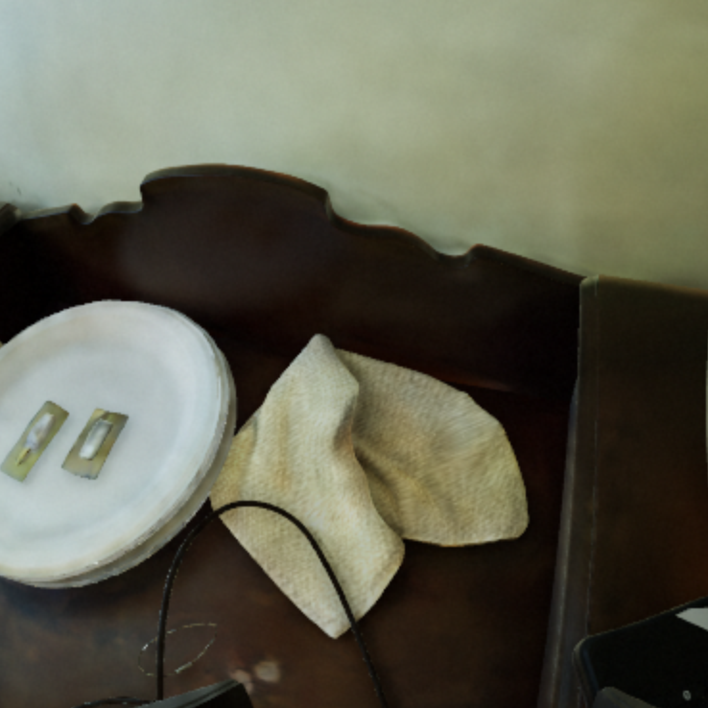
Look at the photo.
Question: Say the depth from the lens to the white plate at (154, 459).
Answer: Somewhere near 14.7in.

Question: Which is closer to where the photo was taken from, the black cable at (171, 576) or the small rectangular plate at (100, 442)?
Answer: The black cable is closer to the camera.

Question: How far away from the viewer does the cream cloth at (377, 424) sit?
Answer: About 14.7in.

